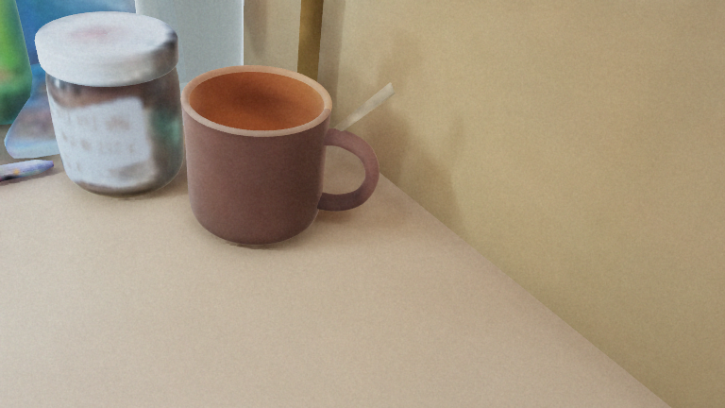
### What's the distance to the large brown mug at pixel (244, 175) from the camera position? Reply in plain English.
From the lens, the large brown mug at pixel (244, 175) is about 36.3 centimetres away.

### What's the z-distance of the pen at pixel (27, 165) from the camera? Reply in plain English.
Looking through the camera, the pen at pixel (27, 165) is about 43.0 centimetres away.

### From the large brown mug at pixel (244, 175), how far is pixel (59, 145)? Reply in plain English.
The vector from the large brown mug at pixel (244, 175) to pixel (59, 145) has a length of 14.9 centimetres.

